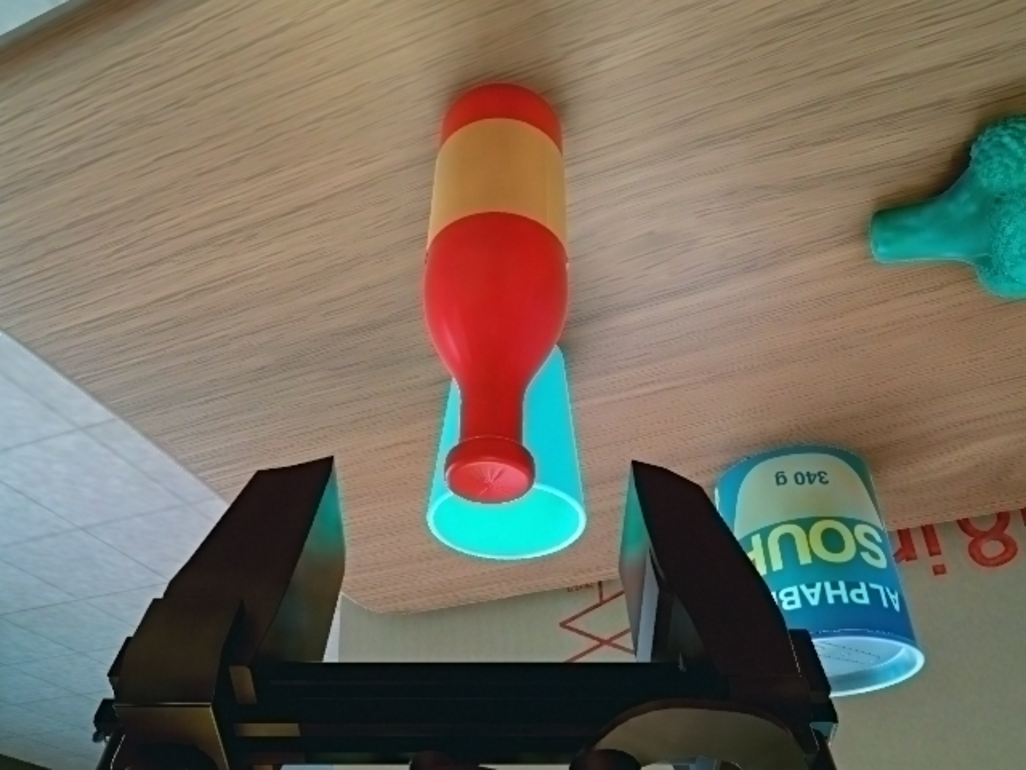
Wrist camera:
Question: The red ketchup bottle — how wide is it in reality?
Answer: The red ketchup bottle: about 0.031 meters.

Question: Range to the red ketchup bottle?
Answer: About 0.170 meters from the camera.

